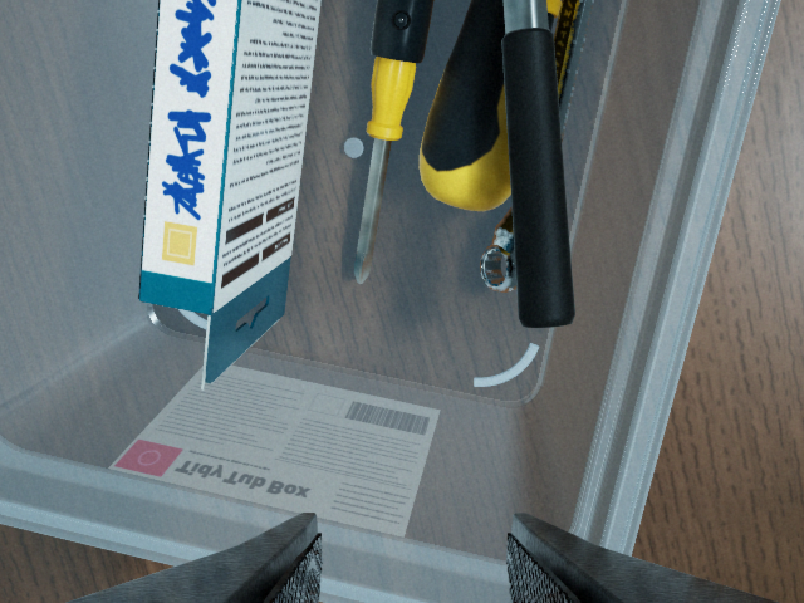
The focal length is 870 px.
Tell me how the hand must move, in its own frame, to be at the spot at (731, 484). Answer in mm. Go 113 mm right, 60 mm down and 139 mm forward.
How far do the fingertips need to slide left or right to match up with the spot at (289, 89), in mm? For the spot at (289, 89): 36 mm left.
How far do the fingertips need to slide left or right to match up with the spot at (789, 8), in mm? For the spot at (789, 8): 115 mm right.
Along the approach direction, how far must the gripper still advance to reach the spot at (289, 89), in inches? I'd say 5 in.
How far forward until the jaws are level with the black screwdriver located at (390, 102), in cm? Around 14 cm to go.
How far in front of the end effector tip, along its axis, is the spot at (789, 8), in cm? It's 14 cm.
